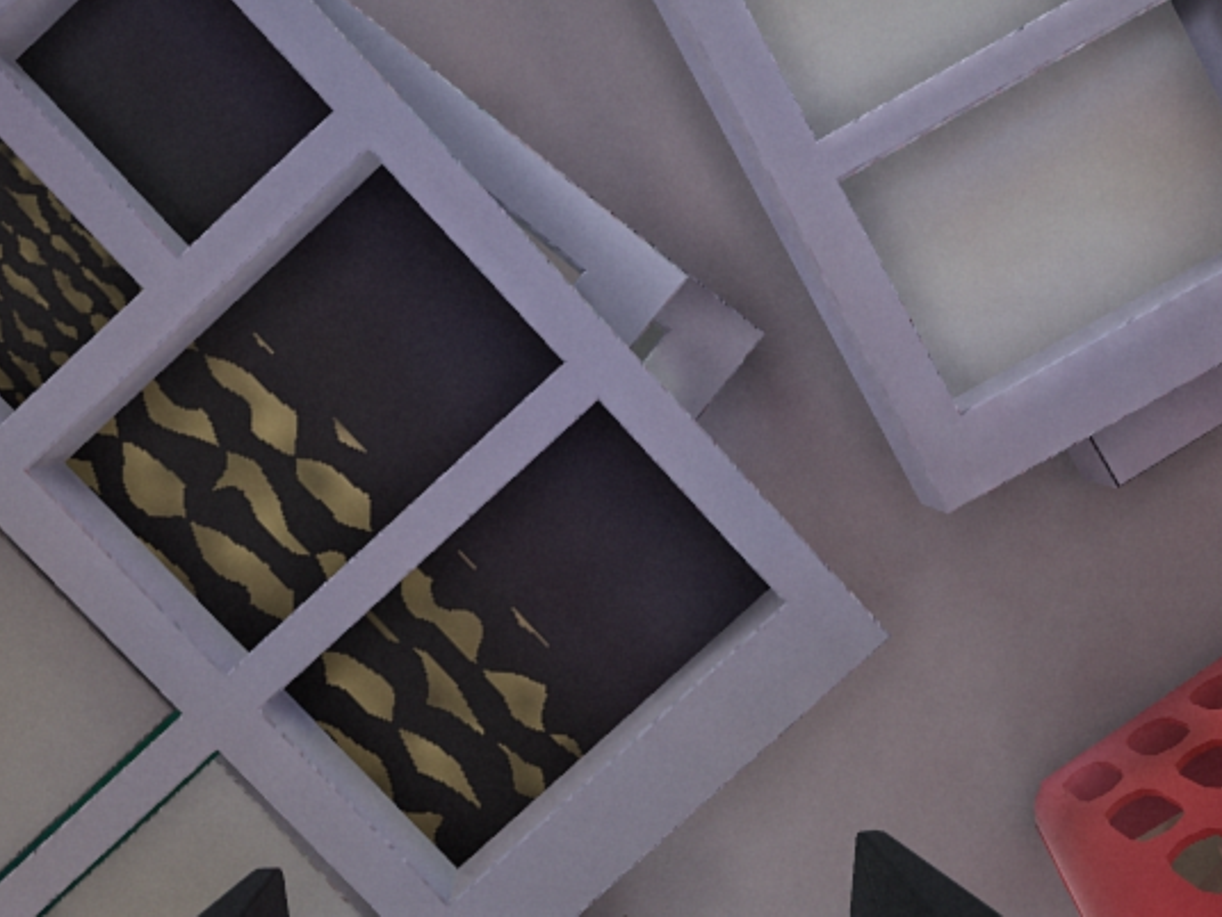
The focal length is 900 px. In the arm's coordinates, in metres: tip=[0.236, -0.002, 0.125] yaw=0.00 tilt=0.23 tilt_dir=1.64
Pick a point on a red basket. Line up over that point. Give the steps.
Red basket: pixel (1179, 733)
Going straight down, the gripper lands at: (576, 649)
Gap right in the image: about 0.149 m
Gap up in the image: about -0.034 m
Image right, in the arm's axes = (cos(yaw), sin(yaw)) = (cos(0.00), sin(0.00)) = (1.000, 0.000)
Image up, in the arm's axes = (-sin(yaw), cos(yaw)) = (0.000, 1.000)
Move = gap right * image right + gap up * image up = 0.149 * (1.000, 0.000) + (-0.034) * (0.000, 1.000) = (0.149, -0.034) m
Target = tip + move = (0.236, -0.002) + (0.149, -0.034) = (0.385, -0.036) m
Distance to move = sqrt(0.149^2 + (-0.034)^2) = 0.153 m
Already lined up (within 0.02 m)? 0.153 >= 0.02, so no
